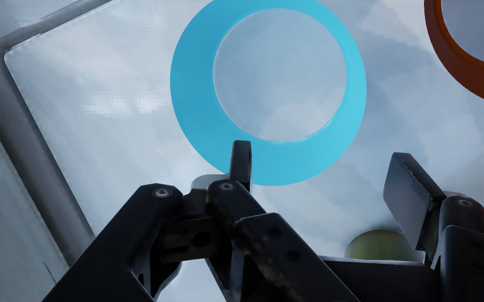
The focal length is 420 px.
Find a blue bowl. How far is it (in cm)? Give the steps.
Location: (270, 163)
Edges: (170, 92), (366, 92)
Size in pixels = 366 - 170 = 196 px
Physical size ~ 12.1 cm
Distance = focal length * physical size / size in pixels = 420 * 12.1 / 196 = 25.9 cm
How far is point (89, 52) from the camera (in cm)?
32.2
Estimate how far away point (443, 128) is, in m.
0.27
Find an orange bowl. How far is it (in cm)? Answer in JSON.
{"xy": [474, 82], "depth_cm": 22.3}
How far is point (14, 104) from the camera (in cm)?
37.0
